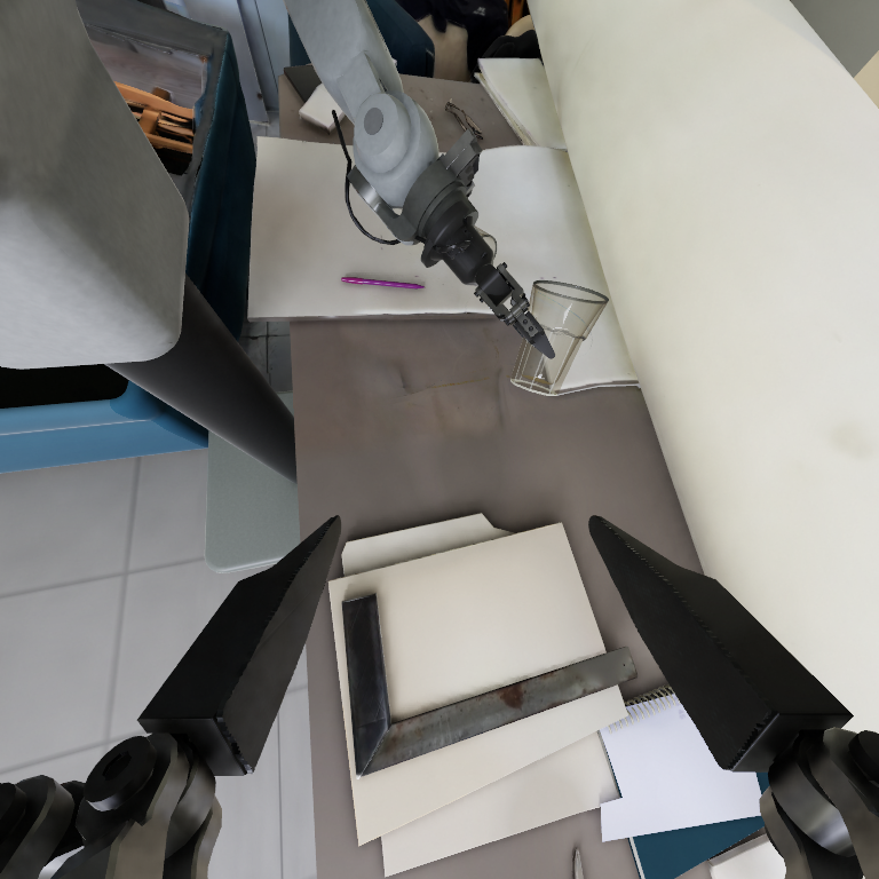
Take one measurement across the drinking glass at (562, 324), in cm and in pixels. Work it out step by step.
Actual span ~ 12.1 cm
Endpoints: (545, 394), (572, 285)
Span in pixels = sqrt((572 - 545)**2 + (394 - 285)**2) = 112 px
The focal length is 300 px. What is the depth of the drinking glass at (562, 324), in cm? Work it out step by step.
Depth = focal length * actual span / span in pixels = 300 * 12.1 / 112 = 32.4 cm
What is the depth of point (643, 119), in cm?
46.0
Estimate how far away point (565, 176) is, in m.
0.703
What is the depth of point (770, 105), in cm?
36.6
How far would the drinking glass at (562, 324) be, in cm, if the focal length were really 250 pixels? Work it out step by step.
Depth = focal length * actual span / span in pixels = 250 * 12.1 / 112 = 27.0 cm
